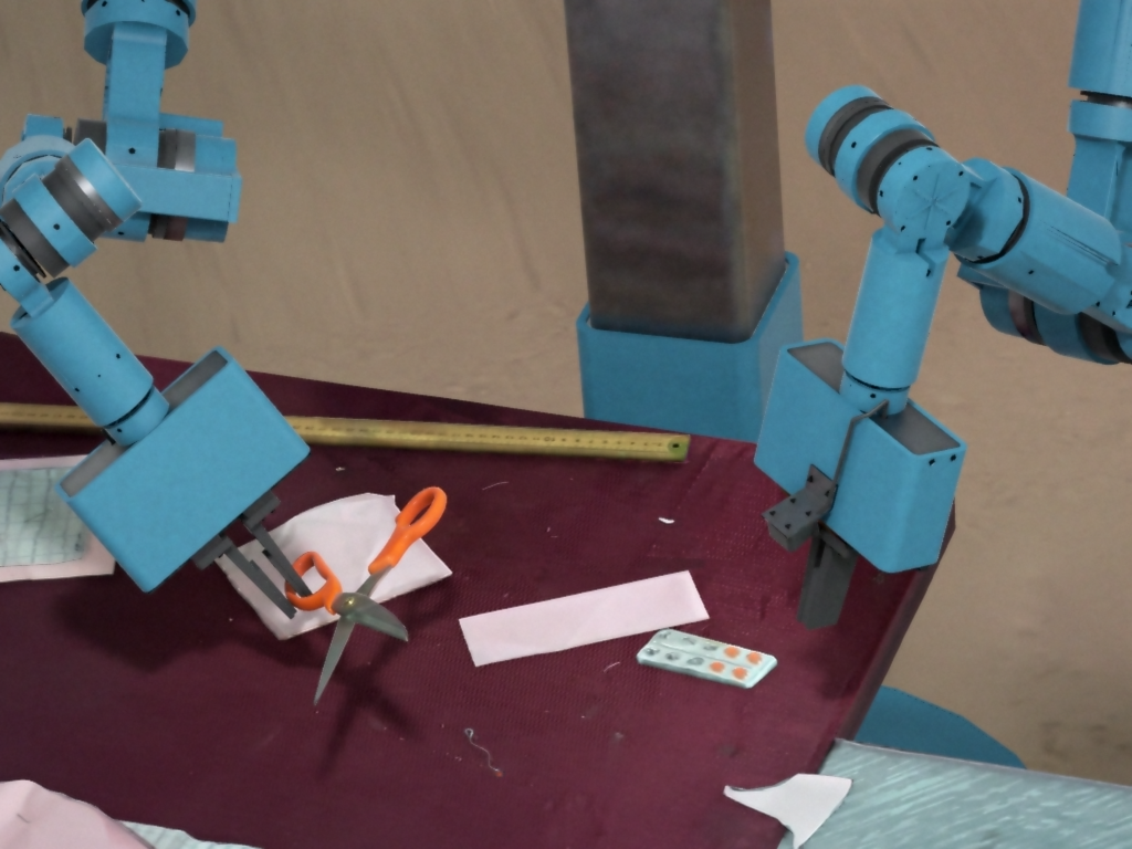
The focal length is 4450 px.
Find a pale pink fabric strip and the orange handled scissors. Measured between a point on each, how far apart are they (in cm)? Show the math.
Pale pink fabric strip: at (579, 621), depth: about 302.6 cm
Orange handled scissors: at (353, 606), depth: about 285.8 cm
Gap across the image: about 14.7 cm
Depth gap = 302.6 - 285.8 = 16.8 cm
Straight-line distance = sqrt(gap across the image^2 + depth gap^2) = sqrt(14.7^2 + 16.8^2) = 22.3 cm
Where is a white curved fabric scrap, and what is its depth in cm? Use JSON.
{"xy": [797, 804], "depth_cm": 283.9}
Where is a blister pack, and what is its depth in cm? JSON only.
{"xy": [664, 649], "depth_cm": 299.1}
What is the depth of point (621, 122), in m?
3.22
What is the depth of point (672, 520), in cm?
312.4
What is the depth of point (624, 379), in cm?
333.3
